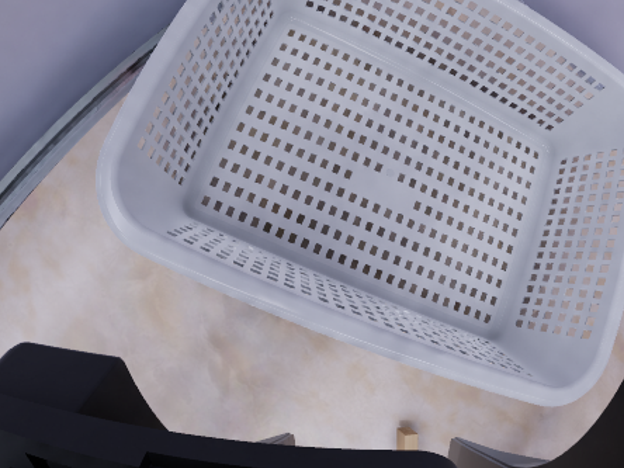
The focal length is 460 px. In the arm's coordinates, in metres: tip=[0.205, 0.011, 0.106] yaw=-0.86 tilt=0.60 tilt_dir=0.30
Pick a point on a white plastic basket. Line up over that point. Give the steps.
White plastic basket: pixel (619, 108)
Going straight down, the gripper lands at: (304, 361)
Gap right in the image ≈ 0.237 m
Gap up in the image ≈ 0.208 m
Image right, in the arm's axes = (cos(yaw), sin(yaw)) = (cos(-0.86), sin(-0.86)) = (0.652, -0.758)
Image up, in the arm's axes = (-sin(yaw), cos(yaw)) = (0.758, 0.652)
Move = gap right × image right + gap up × image up = 0.237 × (0.652, -0.758) + 0.208 × (0.758, 0.652) = (0.312, -0.044) m
Goal = tip + move = (0.205, 0.011) + (0.312, -0.044) = (0.517, -0.033) m
Distance to move = √(0.312² + (-0.044)²) = 0.315 m
Lined up already (within 0.02 m)? 0.315 ≥ 0.02, so no
